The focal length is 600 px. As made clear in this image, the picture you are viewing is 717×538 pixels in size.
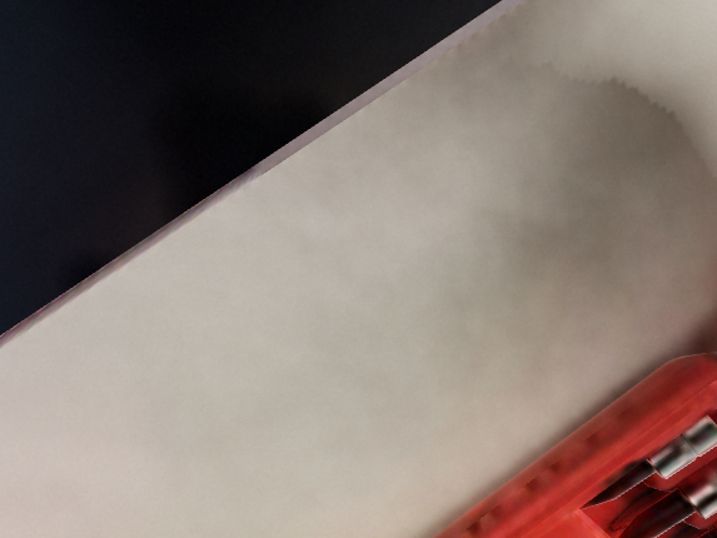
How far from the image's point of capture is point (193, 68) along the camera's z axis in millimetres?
793

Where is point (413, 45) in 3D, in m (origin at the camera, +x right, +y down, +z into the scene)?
(0.076, -0.314, 0.832)

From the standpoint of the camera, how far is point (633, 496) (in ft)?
0.557

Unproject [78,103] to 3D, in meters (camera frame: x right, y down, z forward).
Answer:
(-0.374, -0.223, 0.786)

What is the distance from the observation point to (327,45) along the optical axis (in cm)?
81.1

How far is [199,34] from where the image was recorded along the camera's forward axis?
30.58 inches

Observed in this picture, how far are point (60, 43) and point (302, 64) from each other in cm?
31.1

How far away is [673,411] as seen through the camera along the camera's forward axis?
0.145 m

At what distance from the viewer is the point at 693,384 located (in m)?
0.146

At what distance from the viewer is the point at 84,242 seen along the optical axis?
86.5cm

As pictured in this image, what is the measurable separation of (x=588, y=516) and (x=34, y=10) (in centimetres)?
83.1

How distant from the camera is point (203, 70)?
79.6 cm

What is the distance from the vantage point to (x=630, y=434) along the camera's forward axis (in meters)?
0.148

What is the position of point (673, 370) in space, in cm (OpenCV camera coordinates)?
(7.8, 2.5, 15.3)
